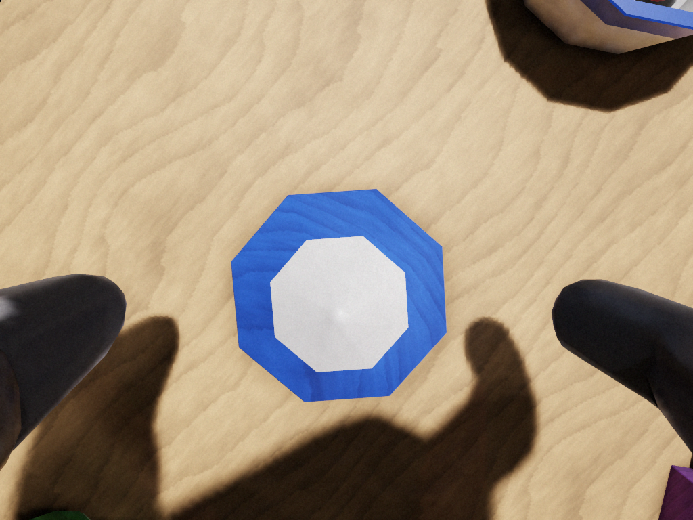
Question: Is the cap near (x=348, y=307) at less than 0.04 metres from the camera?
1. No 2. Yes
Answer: 1. No

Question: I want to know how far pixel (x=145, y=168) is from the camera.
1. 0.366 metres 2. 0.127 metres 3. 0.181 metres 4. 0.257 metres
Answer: 2. 0.127 metres

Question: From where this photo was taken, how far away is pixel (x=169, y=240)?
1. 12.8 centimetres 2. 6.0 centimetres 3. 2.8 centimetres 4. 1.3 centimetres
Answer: 1. 12.8 centimetres

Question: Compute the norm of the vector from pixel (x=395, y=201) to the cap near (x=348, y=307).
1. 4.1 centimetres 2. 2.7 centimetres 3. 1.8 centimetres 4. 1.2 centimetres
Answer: 1. 4.1 centimetres

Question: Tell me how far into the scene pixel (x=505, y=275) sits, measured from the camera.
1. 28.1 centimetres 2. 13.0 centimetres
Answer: 2. 13.0 centimetres

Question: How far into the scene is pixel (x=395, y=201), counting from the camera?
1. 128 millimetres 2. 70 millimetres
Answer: 1. 128 millimetres

